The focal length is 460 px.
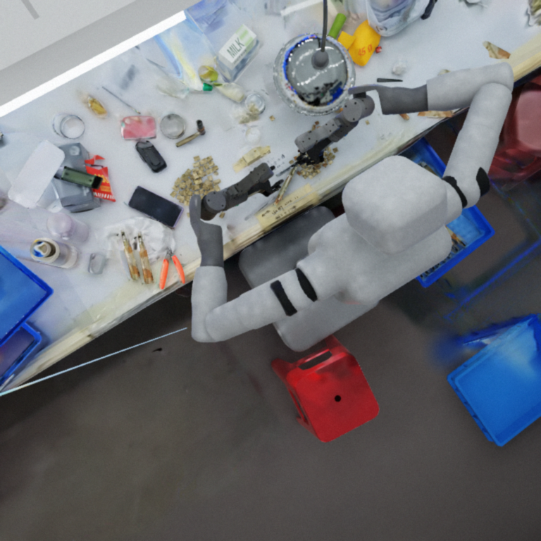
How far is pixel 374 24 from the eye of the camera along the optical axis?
1.52m

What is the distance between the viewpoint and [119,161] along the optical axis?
1470 millimetres

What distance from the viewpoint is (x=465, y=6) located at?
160.3 cm

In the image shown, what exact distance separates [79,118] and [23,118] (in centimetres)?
17.4

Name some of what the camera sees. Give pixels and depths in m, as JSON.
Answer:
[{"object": "crumpled white sheet", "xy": [160, 241], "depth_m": 1.447}, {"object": "orange pliers", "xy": [163, 270], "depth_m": 1.444}, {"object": "shiny dome lamp", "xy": [318, 80], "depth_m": 1.305}, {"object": "dark grey box", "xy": [75, 187], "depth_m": 1.375}]

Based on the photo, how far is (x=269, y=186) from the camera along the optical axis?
134.7cm

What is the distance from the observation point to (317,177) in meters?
1.52

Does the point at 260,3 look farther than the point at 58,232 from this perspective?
Yes

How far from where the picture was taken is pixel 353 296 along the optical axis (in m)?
0.96

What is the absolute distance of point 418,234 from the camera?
78.1 centimetres

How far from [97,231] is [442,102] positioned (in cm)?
106.5

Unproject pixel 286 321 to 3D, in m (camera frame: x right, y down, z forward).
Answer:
(0.069, 0.222, 1.984)

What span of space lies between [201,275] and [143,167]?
1.702ft

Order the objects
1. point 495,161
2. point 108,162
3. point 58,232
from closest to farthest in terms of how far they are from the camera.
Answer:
point 58,232, point 108,162, point 495,161

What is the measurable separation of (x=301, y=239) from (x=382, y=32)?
85.2cm

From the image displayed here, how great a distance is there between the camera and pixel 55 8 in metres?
0.31

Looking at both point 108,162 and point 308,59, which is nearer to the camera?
point 308,59

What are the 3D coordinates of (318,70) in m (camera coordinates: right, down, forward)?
(0.138, -0.569, 1.298)
